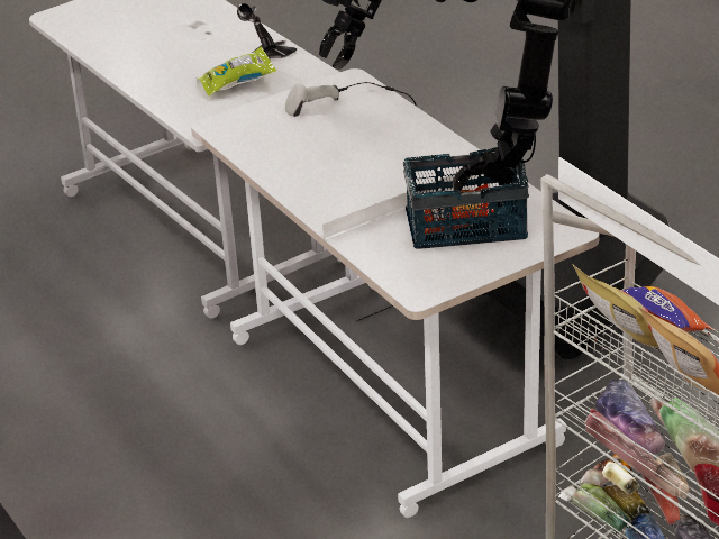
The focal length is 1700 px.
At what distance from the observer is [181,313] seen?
218.66 inches

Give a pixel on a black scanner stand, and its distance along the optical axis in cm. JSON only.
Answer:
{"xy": [269, 43], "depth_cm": 545.4}

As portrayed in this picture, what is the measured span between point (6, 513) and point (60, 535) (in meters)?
0.193

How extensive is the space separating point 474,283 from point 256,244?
44.46 inches

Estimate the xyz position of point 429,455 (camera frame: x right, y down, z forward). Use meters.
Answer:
(0.191, 0.505, 4.628)

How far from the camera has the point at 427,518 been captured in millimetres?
4673

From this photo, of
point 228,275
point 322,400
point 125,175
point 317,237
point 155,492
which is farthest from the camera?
point 125,175

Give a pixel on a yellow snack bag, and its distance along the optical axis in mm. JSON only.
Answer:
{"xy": [603, 299], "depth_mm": 3651}

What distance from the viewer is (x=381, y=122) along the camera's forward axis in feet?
16.381

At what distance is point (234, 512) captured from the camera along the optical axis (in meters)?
4.735

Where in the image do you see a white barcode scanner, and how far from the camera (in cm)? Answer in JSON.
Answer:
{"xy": [292, 104], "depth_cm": 503.9}

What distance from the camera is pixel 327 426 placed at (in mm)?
5030

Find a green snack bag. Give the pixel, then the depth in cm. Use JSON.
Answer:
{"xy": [240, 74], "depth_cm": 526.0}

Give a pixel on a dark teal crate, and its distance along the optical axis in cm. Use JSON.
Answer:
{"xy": [500, 228], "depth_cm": 441.6}

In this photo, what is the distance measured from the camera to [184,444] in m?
4.997

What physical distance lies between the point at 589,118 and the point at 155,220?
5.779ft

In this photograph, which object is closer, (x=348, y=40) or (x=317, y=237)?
(x=317, y=237)

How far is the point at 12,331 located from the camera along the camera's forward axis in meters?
5.521

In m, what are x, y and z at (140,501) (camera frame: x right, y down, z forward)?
(-0.615, 0.653, 4.796)

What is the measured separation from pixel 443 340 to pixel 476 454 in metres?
0.562

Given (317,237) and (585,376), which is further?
(585,376)

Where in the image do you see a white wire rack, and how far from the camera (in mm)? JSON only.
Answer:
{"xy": [603, 219], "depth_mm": 3495}

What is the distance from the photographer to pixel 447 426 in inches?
196.85
